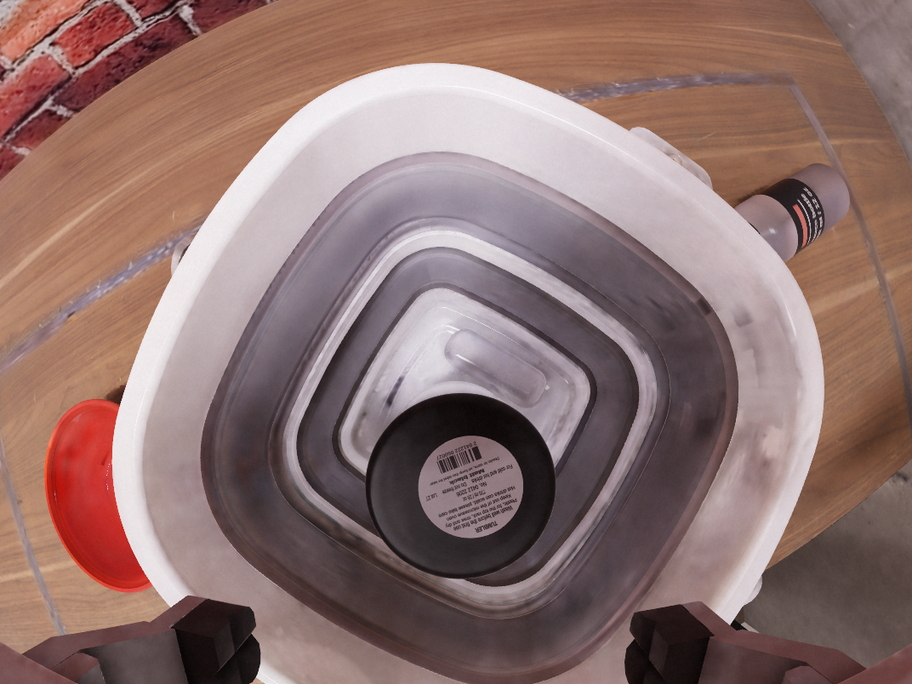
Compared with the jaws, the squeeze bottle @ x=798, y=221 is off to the right.
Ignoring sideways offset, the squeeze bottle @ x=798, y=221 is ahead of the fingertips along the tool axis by 19.1 centimetres.
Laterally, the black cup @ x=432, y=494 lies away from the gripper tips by 0.5 centimetres left.
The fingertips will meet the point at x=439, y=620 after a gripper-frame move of 0.4 centimetres left, 5.9 centimetres down and 12.0 centimetres forward.
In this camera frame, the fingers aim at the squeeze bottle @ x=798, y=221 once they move up.
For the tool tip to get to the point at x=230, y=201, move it 7.3 centimetres left, 11.7 centimetres up and 4.8 centimetres forward.
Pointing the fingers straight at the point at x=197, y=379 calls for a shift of 9.6 centimetres left and 5.7 centimetres up.
